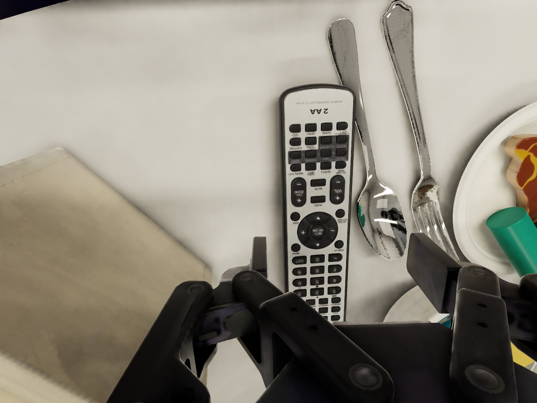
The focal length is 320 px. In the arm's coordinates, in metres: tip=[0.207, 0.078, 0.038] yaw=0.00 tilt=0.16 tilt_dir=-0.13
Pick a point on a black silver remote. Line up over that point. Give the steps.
Black silver remote: at (309, 217)
Going straight down, the gripper lands at: (306, 206)
Gap right in the picture ~ 0.001 m
Gap up in the picture ~ -0.008 m
Picture right, in the arm's axes = (cos(yaw), sin(yaw)) = (cos(0.00), sin(0.00)) = (1.000, 0.000)
Picture up, in the arm's axes = (-sin(yaw), cos(yaw)) = (0.000, 1.000)
Move = gap right * picture right + gap up * picture up = 0.001 * (1.000, 0.000) + (-0.008) * (0.000, 1.000) = (0.001, -0.008) m
Target = tip + move = (0.207, 0.078) + (0.001, -0.008) = (0.208, 0.070) m
Distance to move = sqrt(0.001**2 + (-0.008)**2) = 0.008 m
Lined up before moving (within 0.02 m)? 0.008 < 0.02, so yes
